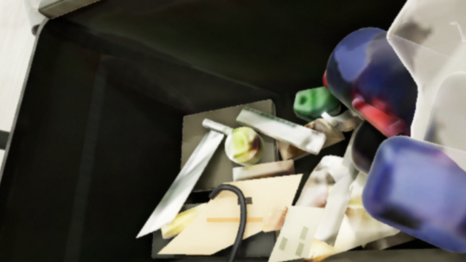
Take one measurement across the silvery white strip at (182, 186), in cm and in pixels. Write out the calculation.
True size ≈ 9.3 cm
Edge pixels: (153, 230), (219, 133)
Apparent size = sqrt((219 - 153)^2 + (230 - 133)^2) = 117 px
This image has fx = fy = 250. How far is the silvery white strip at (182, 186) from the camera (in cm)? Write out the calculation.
Depth = focal length * true size / apparent size = 250 * 9.3 / 117 = 19.9 cm
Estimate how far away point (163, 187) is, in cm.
22.2
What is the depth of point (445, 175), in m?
0.09
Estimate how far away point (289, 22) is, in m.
0.16
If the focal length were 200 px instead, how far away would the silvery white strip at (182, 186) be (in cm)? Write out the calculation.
Depth = focal length * true size / apparent size = 200 * 9.3 / 117 = 15.9 cm
